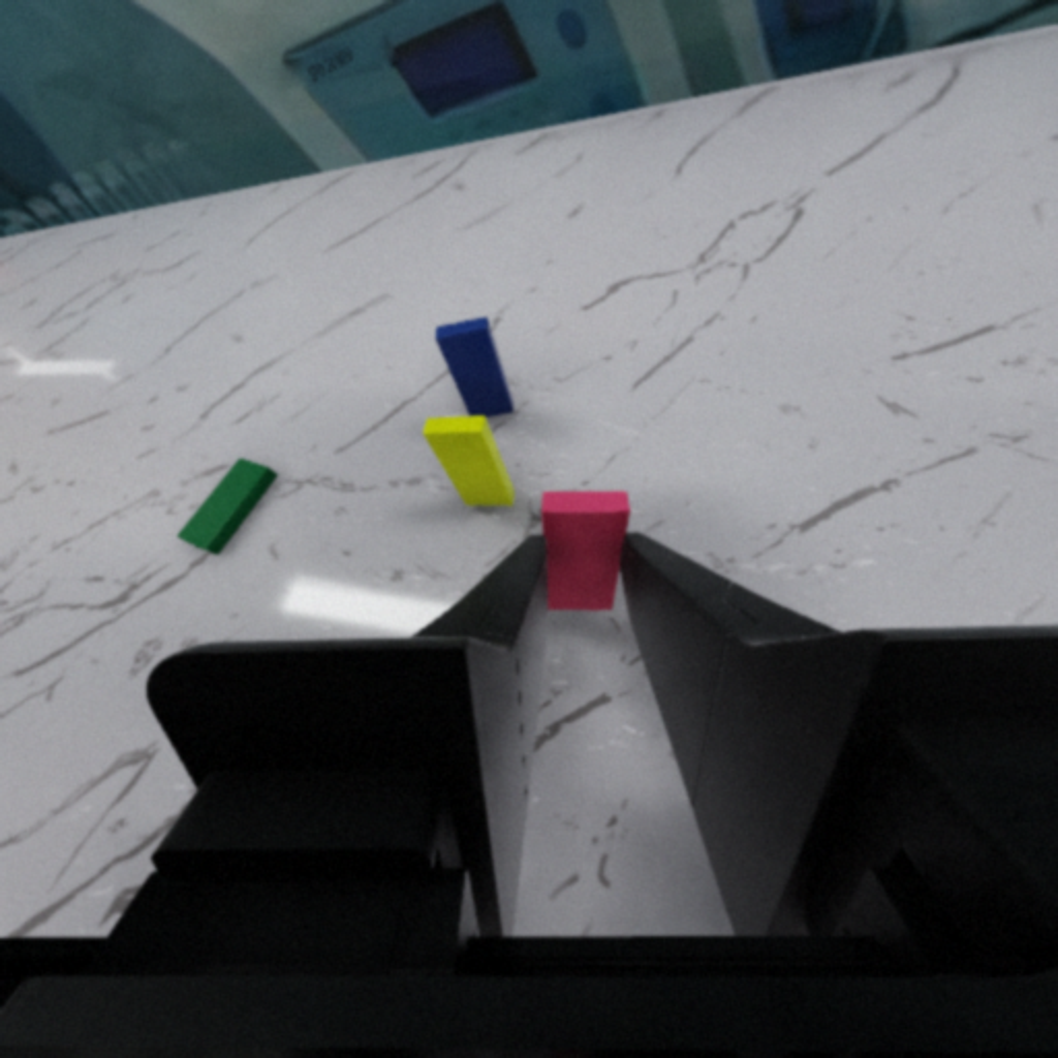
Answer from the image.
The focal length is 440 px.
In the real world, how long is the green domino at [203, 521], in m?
It's 0.043 meters long.
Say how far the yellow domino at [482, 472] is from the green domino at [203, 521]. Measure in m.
Straight line: 0.131 meters.
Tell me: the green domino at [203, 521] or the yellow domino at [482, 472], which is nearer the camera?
Closer: the yellow domino
